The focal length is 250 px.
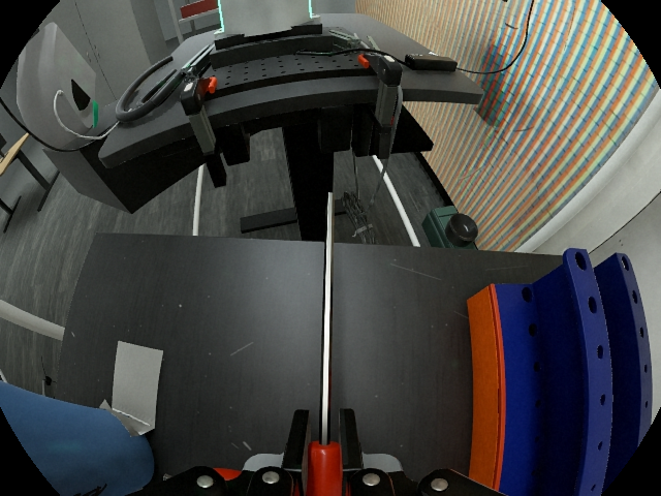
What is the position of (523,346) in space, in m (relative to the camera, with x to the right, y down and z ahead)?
(0.110, 0.056, 0.107)

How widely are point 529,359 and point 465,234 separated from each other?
110.0 centimetres

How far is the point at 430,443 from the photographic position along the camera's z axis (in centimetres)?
11.0

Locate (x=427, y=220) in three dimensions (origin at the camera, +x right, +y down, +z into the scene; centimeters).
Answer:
(50.3, -14.3, 124.6)

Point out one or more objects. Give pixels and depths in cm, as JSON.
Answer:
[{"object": "black cable", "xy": [150, 103], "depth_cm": 24.4}, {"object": "red wrench", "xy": [324, 458], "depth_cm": 7.2}, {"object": "small cable hub", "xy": [426, 59], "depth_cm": 30.2}]

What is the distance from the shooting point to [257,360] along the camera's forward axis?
136mm

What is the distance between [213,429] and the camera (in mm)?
113

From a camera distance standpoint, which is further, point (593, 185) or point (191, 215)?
point (191, 215)

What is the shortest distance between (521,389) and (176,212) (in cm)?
168.8

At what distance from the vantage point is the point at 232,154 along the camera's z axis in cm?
31.6

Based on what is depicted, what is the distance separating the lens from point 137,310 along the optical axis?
0.477 feet

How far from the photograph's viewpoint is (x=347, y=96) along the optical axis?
278mm

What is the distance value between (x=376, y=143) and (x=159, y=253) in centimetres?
29.0

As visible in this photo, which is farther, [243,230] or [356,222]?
[243,230]

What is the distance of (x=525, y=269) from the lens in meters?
0.17

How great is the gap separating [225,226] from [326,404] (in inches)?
53.83

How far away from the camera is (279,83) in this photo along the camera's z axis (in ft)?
0.91

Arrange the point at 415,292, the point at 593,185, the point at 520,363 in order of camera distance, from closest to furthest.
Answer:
the point at 520,363 → the point at 415,292 → the point at 593,185
